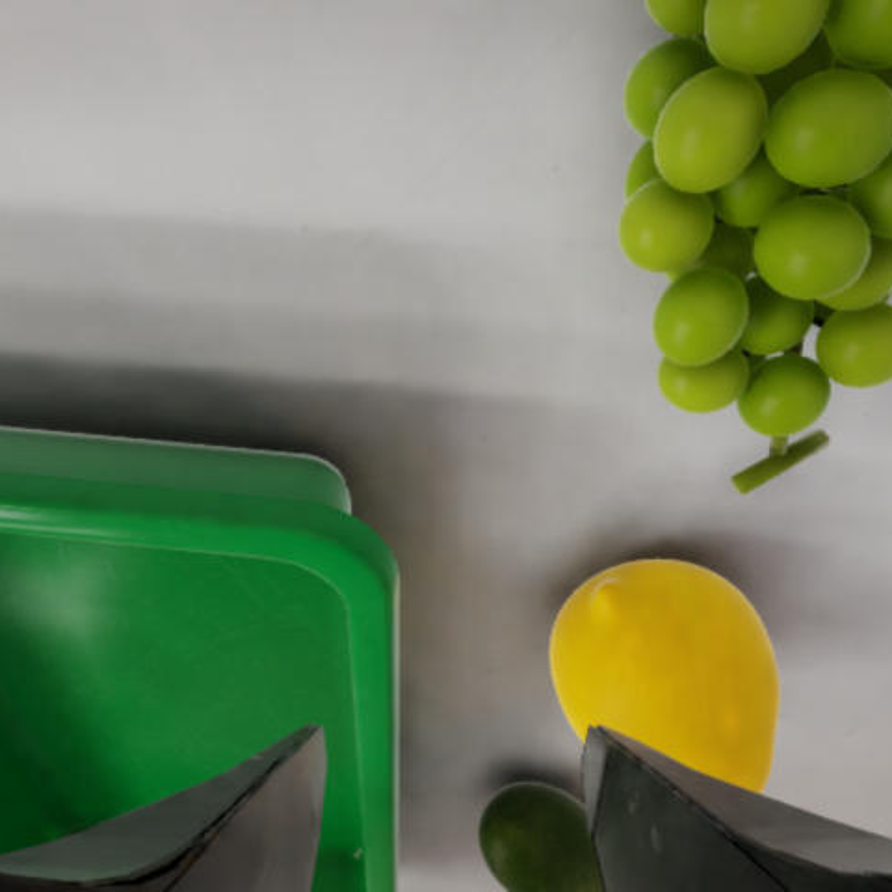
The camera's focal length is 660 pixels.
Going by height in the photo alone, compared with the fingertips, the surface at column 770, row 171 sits higher.
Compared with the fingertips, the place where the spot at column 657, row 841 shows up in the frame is lower.
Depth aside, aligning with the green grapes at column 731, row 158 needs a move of 1.9 inches to the right and 3.5 inches up.
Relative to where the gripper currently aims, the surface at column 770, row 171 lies 2.3 inches to the right and 3.4 inches up.
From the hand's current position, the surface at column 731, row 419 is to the right.
